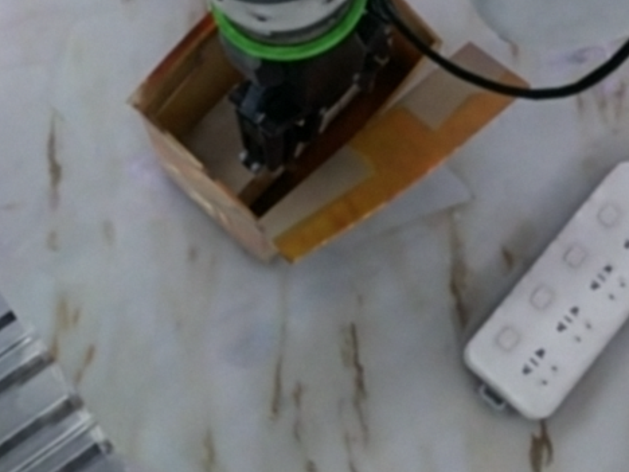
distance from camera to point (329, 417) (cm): 80.1
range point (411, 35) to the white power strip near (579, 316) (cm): 36.8
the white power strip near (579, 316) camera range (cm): 78.5
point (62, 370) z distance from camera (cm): 81.1
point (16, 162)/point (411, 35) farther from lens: point (16, 162)
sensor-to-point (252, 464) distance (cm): 79.5
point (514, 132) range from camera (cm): 84.5
